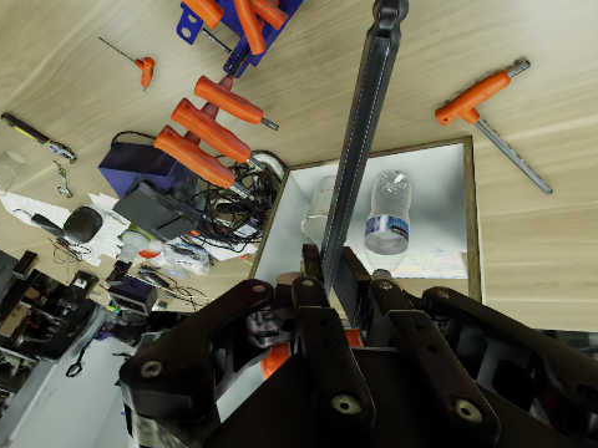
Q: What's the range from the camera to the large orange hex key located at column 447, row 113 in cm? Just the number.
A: 49.6
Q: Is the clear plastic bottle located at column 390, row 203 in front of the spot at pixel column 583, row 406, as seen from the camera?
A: no
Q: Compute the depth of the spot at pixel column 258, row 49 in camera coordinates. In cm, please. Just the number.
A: 34.6
